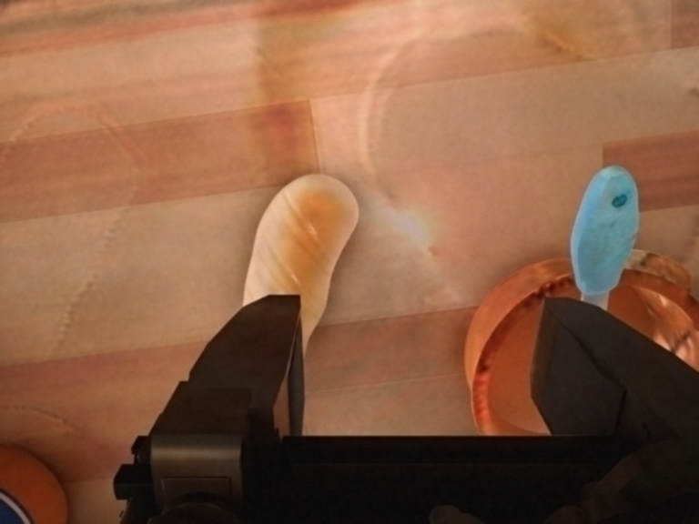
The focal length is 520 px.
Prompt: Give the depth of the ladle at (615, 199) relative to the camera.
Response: Looks like 13.9 centimeters.

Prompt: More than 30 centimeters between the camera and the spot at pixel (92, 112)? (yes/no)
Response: No

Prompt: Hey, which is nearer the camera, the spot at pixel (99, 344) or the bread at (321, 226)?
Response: The bread at (321, 226) is nearer.

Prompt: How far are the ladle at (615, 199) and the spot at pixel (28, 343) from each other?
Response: Around 22.6 centimeters, point to point.

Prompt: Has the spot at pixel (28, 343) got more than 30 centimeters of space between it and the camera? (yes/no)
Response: No

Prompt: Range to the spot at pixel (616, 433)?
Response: The spot at pixel (616, 433) sits about 8.4 centimeters away.

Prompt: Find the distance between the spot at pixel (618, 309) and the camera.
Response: Approximately 21.3 centimeters.

